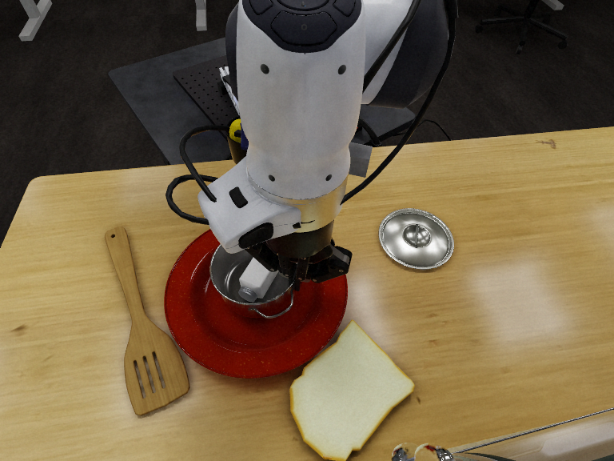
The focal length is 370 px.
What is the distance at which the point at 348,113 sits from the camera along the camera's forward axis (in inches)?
9.45

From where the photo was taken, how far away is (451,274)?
1.863 feet

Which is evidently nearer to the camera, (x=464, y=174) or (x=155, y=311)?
(x=155, y=311)

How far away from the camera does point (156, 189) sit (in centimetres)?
65.9

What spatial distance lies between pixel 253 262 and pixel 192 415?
20.3 centimetres

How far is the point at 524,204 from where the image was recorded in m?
0.657

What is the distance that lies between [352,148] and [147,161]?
1754 mm

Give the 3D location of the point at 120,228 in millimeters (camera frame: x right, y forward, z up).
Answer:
(-303, 598, 3)

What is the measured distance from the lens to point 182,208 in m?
0.634

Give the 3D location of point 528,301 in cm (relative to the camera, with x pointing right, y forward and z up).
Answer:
(32.7, 54.3, -10.4)

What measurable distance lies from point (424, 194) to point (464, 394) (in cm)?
33.8

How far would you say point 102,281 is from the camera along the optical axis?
54.7 centimetres

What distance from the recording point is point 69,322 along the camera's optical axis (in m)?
0.508

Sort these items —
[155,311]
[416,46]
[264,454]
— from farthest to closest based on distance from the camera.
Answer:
[155,311]
[264,454]
[416,46]

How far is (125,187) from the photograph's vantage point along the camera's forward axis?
2.164 ft

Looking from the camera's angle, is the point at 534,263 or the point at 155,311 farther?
the point at 534,263

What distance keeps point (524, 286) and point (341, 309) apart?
0.288 metres
